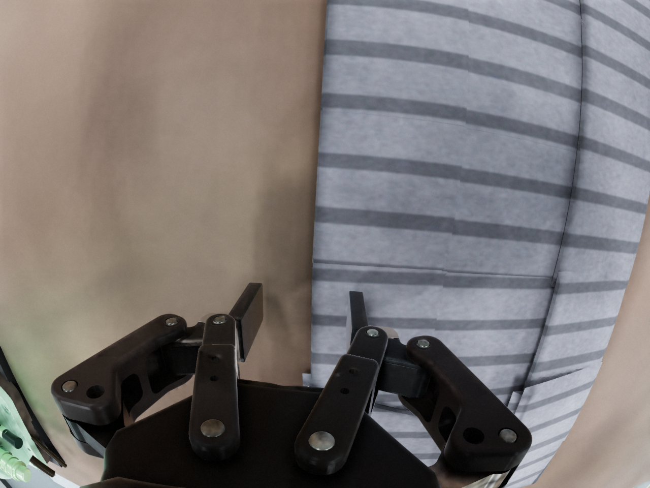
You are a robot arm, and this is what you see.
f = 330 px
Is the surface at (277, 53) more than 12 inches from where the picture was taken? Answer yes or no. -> No
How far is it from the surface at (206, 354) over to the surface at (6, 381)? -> Around 14.5 inches, point to point.
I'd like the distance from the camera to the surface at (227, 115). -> That's 5.8 inches.
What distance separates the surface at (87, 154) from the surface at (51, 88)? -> About 2.4 inches apart.
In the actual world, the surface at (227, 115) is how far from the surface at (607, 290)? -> Roughly 9.6 inches in a straight line.
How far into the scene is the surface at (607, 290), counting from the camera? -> The depth is 6.0 inches.
